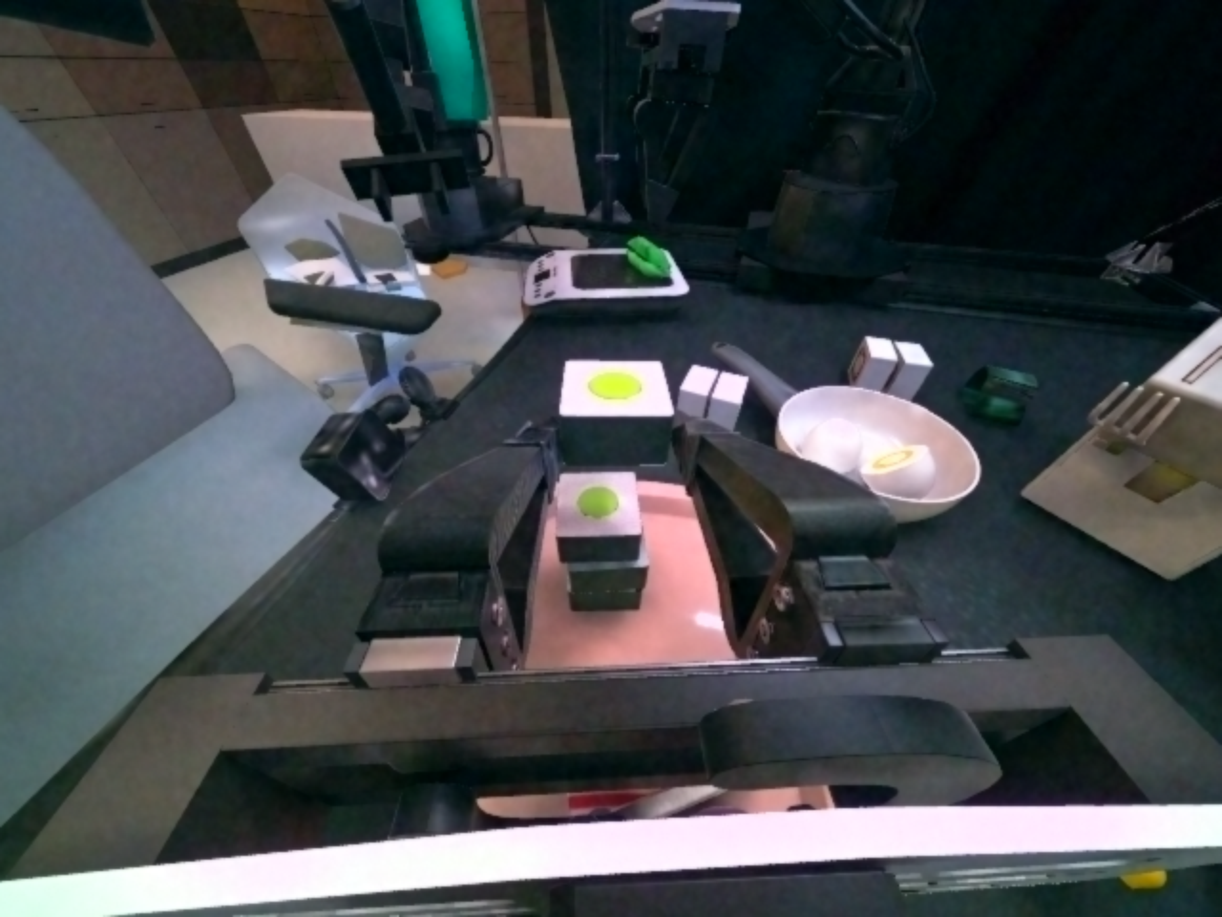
Comparing the toy sushi block at (598, 516) with the white sushi slice at (871, 367), the nearer to the camera is the toy sushi block.
The physical width of the toy sushi block at (598, 516) comes out to 4cm.
